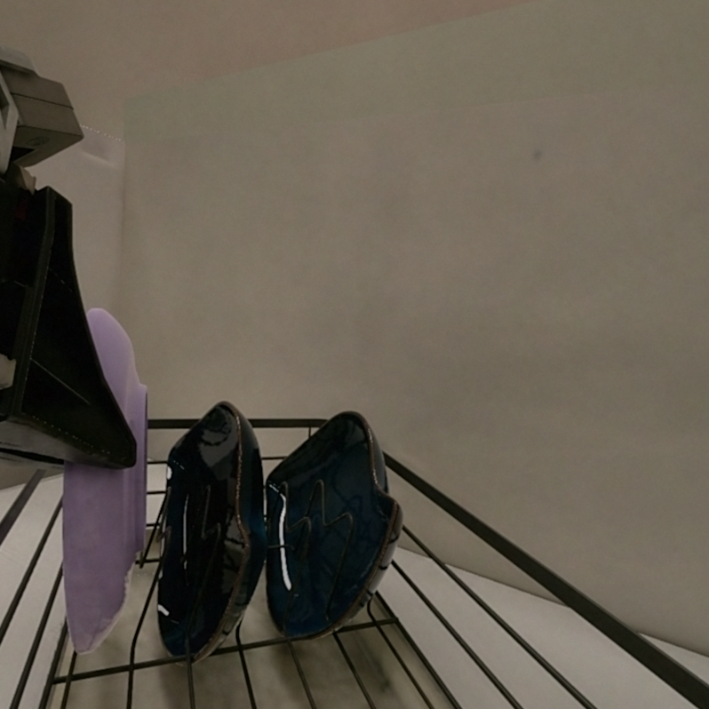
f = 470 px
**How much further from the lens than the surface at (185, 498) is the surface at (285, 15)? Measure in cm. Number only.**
26.5

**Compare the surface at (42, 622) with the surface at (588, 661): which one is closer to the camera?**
surface at (42, 622)

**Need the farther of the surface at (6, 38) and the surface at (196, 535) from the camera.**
surface at (6, 38)

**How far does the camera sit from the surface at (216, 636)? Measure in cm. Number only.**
24.4

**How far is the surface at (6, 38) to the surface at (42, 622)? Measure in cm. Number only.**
127.4

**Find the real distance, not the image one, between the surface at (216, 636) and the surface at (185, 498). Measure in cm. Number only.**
17.0

